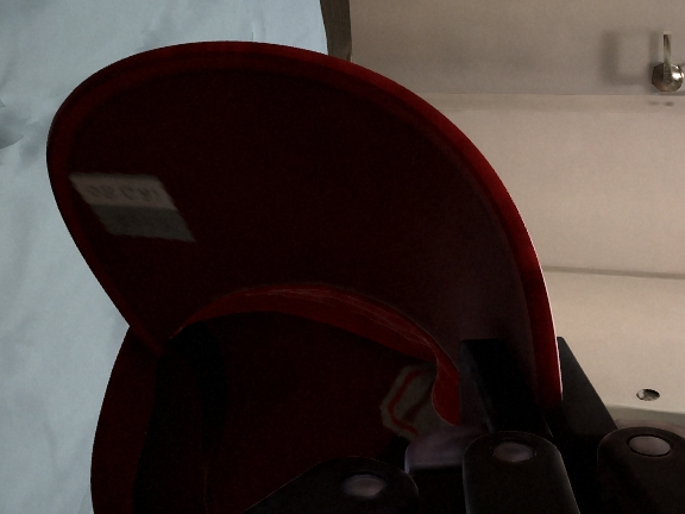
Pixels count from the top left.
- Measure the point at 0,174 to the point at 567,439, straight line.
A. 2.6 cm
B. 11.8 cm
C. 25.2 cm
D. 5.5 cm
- C
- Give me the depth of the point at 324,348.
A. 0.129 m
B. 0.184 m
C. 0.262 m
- C
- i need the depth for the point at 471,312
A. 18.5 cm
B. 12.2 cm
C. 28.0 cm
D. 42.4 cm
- A
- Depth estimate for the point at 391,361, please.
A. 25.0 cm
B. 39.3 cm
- A
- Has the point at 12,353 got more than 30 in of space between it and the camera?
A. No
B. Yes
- A
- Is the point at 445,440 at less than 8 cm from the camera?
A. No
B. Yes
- A
